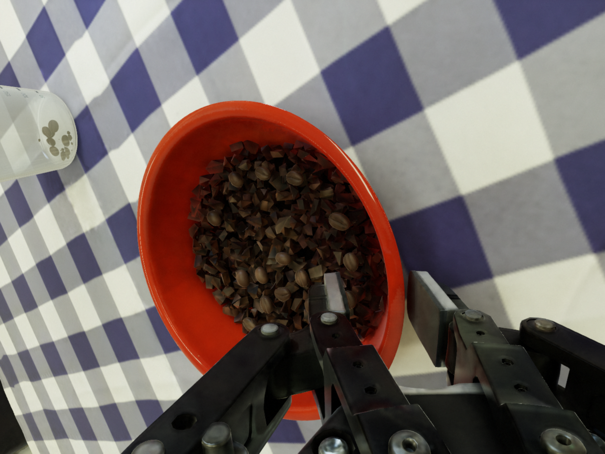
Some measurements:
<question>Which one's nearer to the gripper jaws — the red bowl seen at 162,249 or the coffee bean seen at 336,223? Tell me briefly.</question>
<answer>I'd say the coffee bean.</answer>
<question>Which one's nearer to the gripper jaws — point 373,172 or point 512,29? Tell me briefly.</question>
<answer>I'd say point 373,172.</answer>
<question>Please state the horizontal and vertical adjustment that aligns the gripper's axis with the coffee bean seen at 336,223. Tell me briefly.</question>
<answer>Move the gripper 14 millimetres left and 22 millimetres up.</answer>
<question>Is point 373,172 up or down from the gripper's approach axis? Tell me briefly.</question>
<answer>The gripper should go up.</answer>
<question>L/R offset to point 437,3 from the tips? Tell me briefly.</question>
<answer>It comes to 29 millimetres right.</answer>
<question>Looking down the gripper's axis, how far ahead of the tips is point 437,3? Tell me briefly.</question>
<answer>Roughly 41 millimetres.</answer>
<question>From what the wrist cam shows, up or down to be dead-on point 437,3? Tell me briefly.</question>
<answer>Up from the camera's view.</answer>
